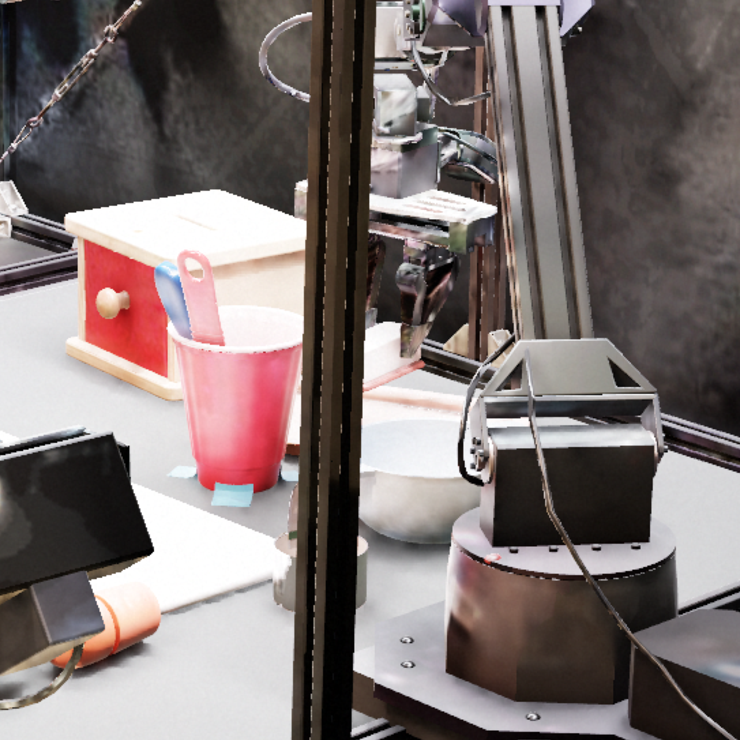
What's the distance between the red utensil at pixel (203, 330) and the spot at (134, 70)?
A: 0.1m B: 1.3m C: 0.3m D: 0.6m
D

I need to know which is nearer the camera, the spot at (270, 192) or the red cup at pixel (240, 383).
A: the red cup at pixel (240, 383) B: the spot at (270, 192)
A

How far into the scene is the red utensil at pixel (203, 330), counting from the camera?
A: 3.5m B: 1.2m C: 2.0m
C

